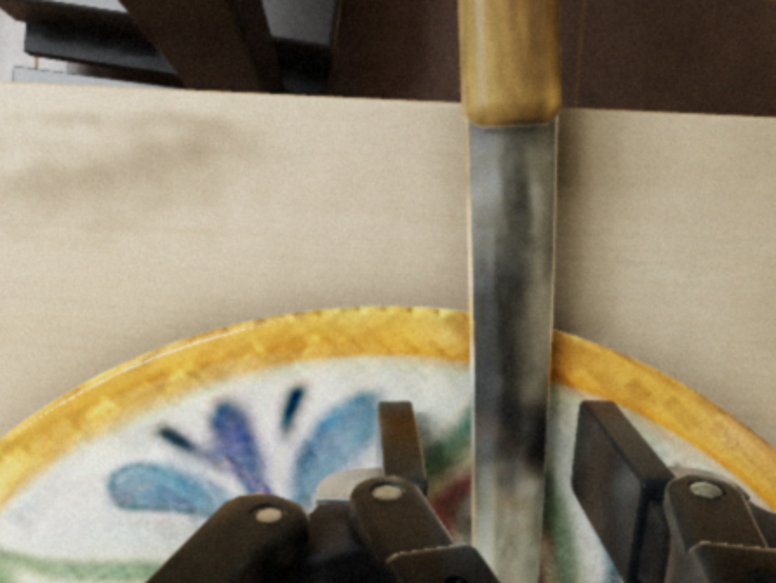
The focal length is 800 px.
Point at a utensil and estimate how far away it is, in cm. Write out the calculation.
Location: (521, 247)
Edge pixels: (470, 304), (553, 302)
Span in pixels = sqrt((553 - 470)^2 + (304 - 302)^2) = 83 px
Physical span: about 1.7 cm
Distance = focal length * physical span / span in pixels = 800 * 1.7 / 83 = 16.4 cm
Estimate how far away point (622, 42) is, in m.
1.08
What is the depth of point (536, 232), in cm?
16.2
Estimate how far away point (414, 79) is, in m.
1.08
